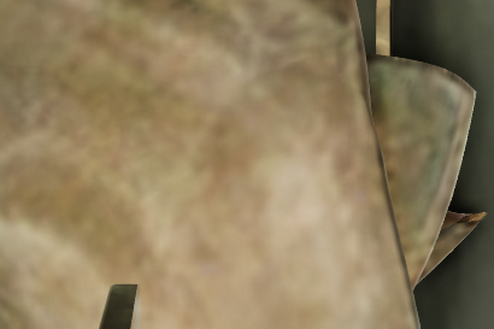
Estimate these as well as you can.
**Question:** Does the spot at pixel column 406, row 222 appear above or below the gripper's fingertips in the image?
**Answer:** above

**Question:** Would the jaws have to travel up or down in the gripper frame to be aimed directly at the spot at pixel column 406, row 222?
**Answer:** down

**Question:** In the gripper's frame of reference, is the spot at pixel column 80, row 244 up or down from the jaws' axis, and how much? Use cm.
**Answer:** 1.9 centimeters down

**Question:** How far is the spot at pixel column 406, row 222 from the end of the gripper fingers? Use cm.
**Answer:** 14.2 centimeters

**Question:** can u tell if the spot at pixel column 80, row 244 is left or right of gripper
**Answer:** left

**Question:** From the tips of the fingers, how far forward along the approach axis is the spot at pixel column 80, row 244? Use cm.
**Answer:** 8.3 centimeters

